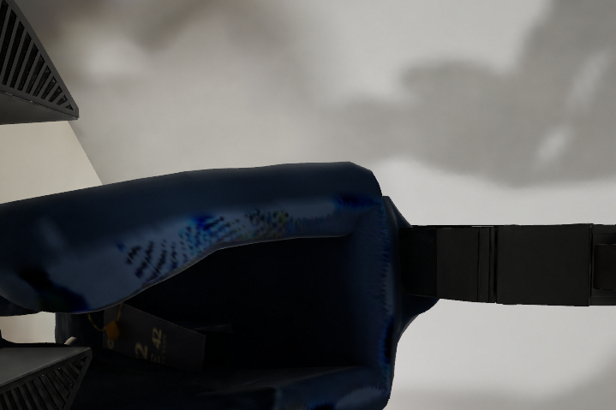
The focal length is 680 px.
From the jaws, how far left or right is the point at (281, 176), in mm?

59 mm to the right

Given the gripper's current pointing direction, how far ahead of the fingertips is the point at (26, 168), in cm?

27.3 cm

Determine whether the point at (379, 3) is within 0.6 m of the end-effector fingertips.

yes

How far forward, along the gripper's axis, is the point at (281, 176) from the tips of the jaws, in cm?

4.9 cm

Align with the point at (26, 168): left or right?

left

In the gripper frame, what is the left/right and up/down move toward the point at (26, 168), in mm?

156 mm to the left, then 43 mm up

